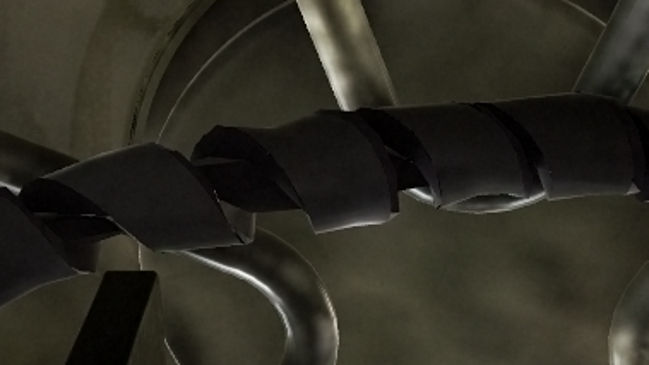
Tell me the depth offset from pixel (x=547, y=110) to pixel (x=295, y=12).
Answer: 0.040 m
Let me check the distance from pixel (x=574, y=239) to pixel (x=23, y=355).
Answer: 0.109 m
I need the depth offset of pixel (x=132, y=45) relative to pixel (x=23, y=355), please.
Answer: -0.032 m
